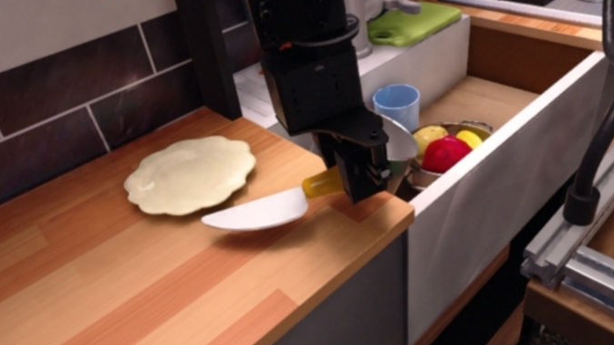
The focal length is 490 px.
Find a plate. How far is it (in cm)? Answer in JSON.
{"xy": [205, 174], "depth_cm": 37.2}
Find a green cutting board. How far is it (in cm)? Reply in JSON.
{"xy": [397, 25], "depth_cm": 56.9}
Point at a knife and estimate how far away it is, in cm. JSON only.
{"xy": [259, 213], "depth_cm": 30.4}
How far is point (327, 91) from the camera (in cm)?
26.0
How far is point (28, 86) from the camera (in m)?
0.358
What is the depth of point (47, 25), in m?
0.352
